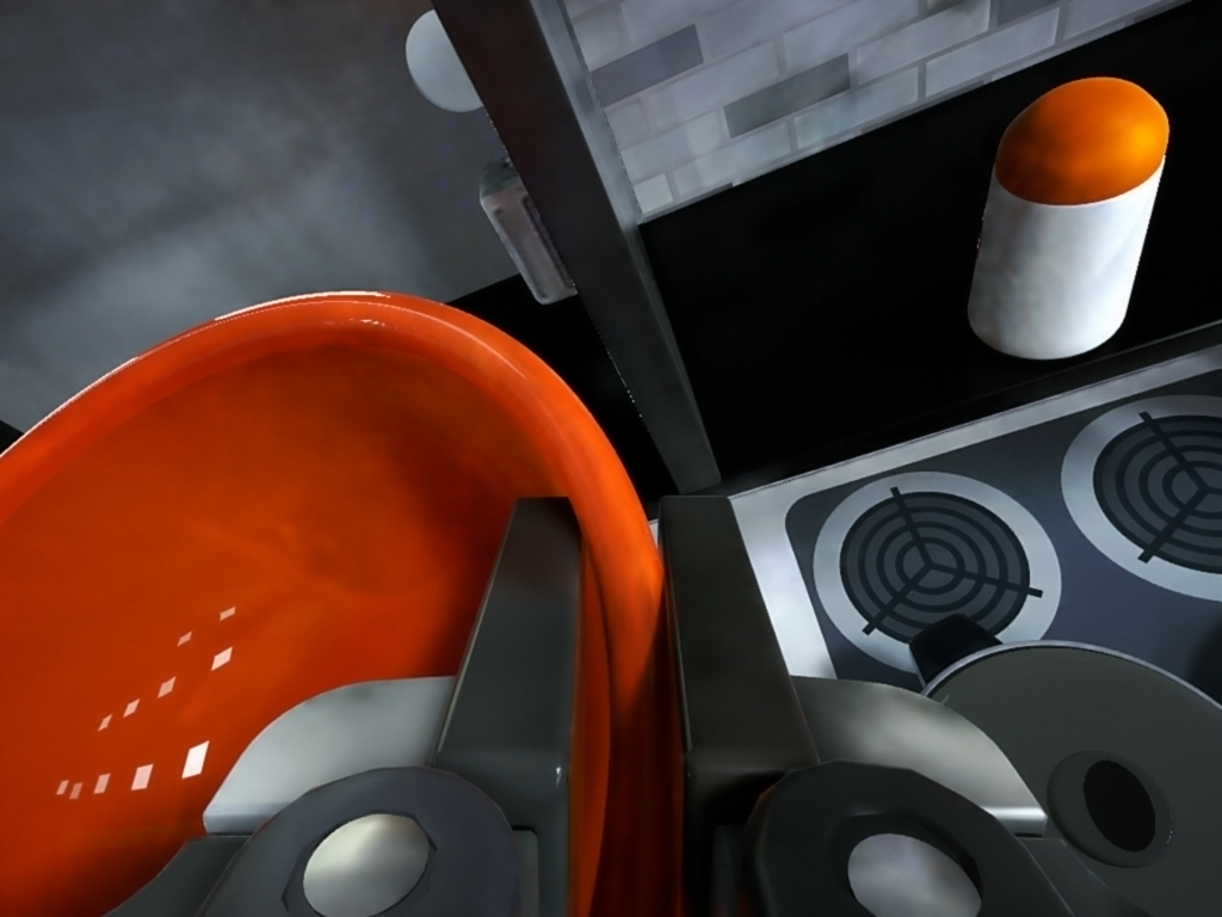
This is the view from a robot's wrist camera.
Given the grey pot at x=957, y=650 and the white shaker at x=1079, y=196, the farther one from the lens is the grey pot.
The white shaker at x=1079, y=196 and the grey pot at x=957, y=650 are 20.0 centimeters apart.
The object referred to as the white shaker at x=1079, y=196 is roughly 6.0 centimeters long.
